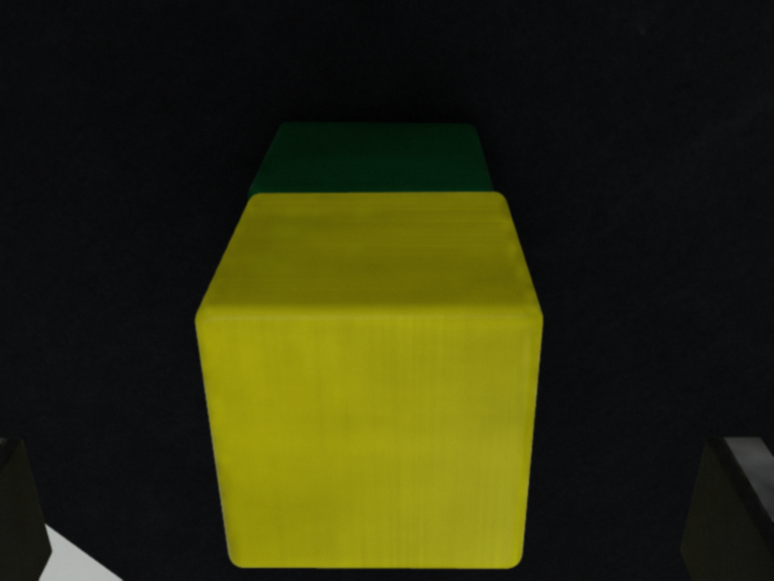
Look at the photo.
Prompt: relative position of pixel <164, 490> wrt fingertips in gripper coords
Answer in a sentence.
Response: For the tool tip to get to pixel <164, 490>, move it 6.8 centimeters to the left, 10.2 centimeters down and 9.8 centimeters forward.

Prompt: How far past the fingertips, in the pointing direction, is pixel <149, 476>? Answer in a sentence.
Response: The remaining forward travel before the fingers are even with pixel <149, 476> is 9.8 centimeters.

Prompt: How far off is pixel <549, 354> from the hand's fingertips? Answer in a sentence.
Response: Right now, pixel <549, 354> is 11.9 centimeters from the gripper tips.

Prompt: Please tell me how far I should go up or down in the gripper's own frame to center on pixel <149, 476>. Answer in a sentence.
Response: In the tool frame, the up-or-down offset from the tool line to pixel <149, 476> is 9.6 centimeters down.

